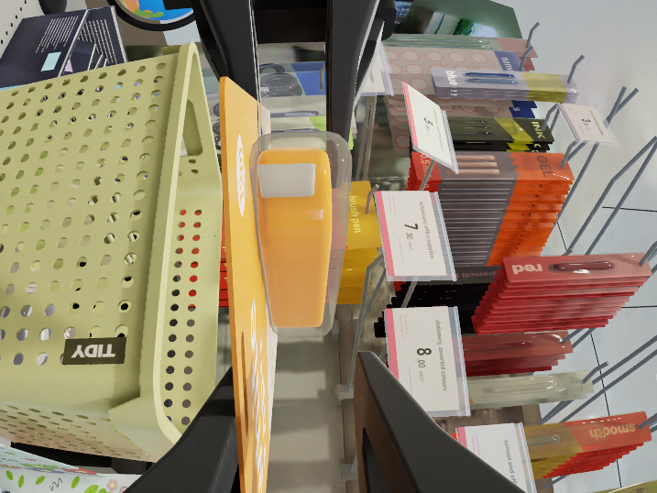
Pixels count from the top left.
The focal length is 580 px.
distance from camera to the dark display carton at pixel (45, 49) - 0.523 m
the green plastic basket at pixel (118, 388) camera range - 0.287 m
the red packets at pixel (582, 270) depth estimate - 0.482 m
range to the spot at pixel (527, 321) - 0.546 m
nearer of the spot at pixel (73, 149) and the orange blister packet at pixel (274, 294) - The orange blister packet at pixel (274, 294)
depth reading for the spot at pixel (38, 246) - 0.494 m
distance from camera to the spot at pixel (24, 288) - 0.318 m
